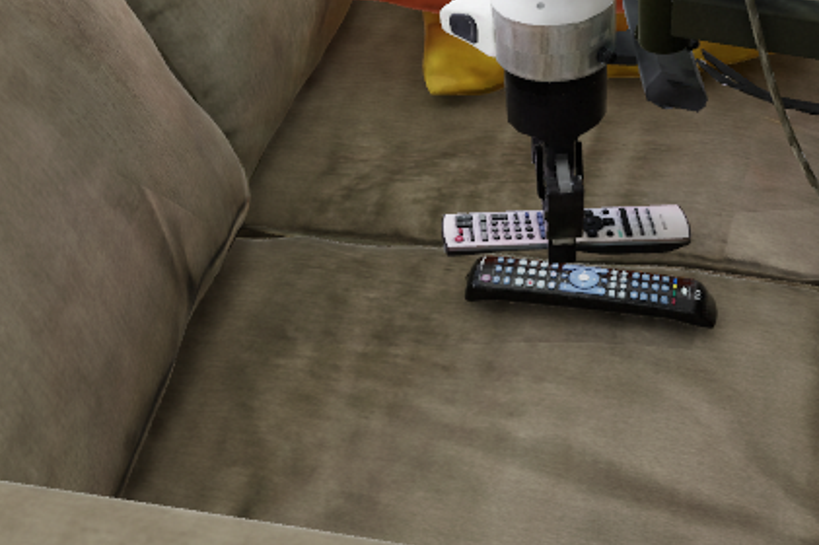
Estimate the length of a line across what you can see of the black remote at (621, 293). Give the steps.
Actual size ≈ 21.4 cm
Opposite edges: (466, 276), (715, 304)
Size in pixels = √((715 − 466)² + (304 − 276)²) = 251 px
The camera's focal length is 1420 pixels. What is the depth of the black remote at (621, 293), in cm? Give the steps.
Distance = focal length × actual size / size in pixels = 1420 × 21.4 / 251 = 121.1 cm
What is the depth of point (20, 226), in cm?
100.1
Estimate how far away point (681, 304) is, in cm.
121.5
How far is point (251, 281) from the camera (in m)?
1.33
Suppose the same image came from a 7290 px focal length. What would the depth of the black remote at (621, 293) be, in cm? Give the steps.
Distance = focal length × actual size / size in pixels = 7290 × 21.4 / 251 = 621.5 cm
